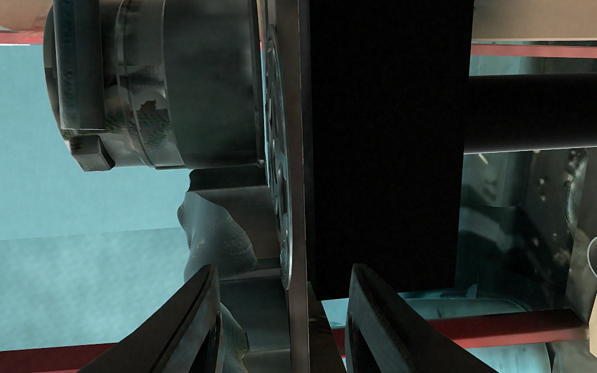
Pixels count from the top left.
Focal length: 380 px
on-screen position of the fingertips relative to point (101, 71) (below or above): below
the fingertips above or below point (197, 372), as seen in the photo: above
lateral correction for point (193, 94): left
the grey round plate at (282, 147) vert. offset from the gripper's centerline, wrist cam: 3 centimetres up
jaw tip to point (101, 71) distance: 15 centimetres
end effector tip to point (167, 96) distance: 14 centimetres
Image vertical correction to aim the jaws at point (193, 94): up
